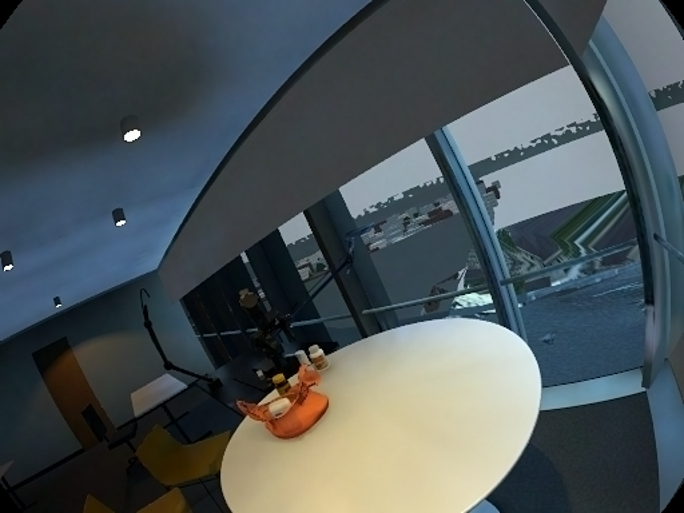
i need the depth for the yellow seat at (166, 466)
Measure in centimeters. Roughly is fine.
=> Roughly 104 centimetres from the viewpoint.
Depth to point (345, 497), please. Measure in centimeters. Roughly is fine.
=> Estimated at 39 centimetres.
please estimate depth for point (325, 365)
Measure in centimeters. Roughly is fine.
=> Point (325, 365) sits about 100 centimetres away.
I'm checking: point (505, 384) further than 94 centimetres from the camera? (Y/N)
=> N
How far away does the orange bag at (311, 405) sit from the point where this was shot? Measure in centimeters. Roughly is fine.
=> 71 centimetres from the camera.
